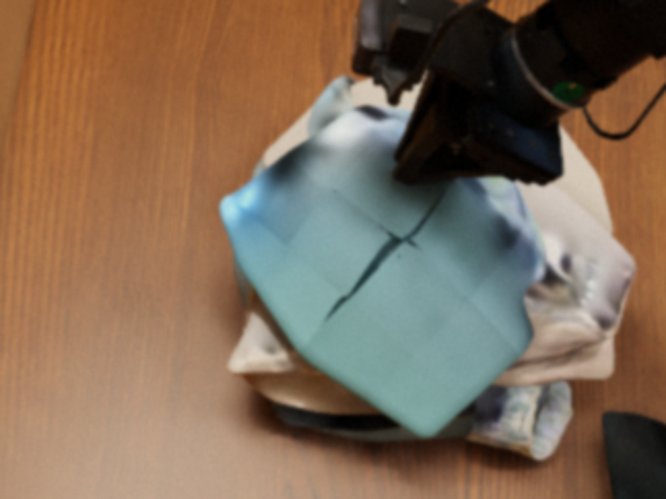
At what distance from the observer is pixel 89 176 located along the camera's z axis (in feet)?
3.459

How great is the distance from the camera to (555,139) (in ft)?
2.518

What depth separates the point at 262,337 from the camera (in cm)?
88.2

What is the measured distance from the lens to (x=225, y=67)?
111.0 centimetres

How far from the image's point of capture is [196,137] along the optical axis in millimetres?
1073

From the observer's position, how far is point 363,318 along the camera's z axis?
2.741 feet

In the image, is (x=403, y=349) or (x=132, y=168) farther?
(x=132, y=168)

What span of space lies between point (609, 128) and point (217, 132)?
31.4 cm

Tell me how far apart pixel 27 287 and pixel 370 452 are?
11.48 inches

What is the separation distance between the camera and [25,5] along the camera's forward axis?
1123mm

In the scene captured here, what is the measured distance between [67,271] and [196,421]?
165 millimetres

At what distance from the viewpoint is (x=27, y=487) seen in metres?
0.918

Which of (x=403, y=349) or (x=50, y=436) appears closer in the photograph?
(x=403, y=349)

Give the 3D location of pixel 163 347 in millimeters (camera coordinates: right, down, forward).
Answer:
(-125, 73, 975)

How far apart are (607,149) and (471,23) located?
347 mm

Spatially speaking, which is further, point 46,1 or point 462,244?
point 46,1

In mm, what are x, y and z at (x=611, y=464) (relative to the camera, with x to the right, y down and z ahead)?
(182, 142, 882)
